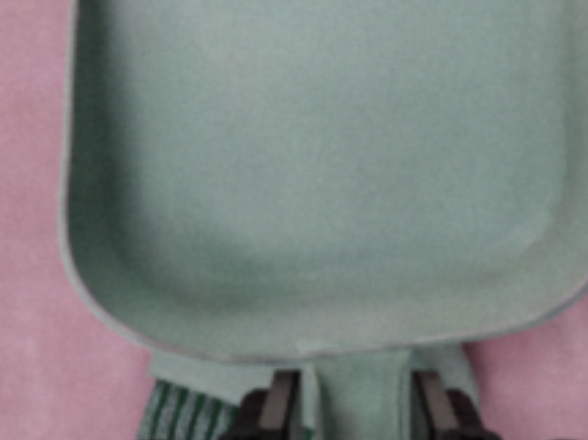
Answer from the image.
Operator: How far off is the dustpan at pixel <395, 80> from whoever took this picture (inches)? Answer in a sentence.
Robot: The dustpan at pixel <395, 80> is at a depth of 8.0 inches.
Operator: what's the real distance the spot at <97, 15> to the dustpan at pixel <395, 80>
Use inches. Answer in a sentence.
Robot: The direct distance between the spot at <97, 15> and the dustpan at pixel <395, 80> works out to 3.3 inches.
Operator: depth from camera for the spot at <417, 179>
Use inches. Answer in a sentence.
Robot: Seen from the camera, the spot at <417, 179> lies at a depth of 8.1 inches.
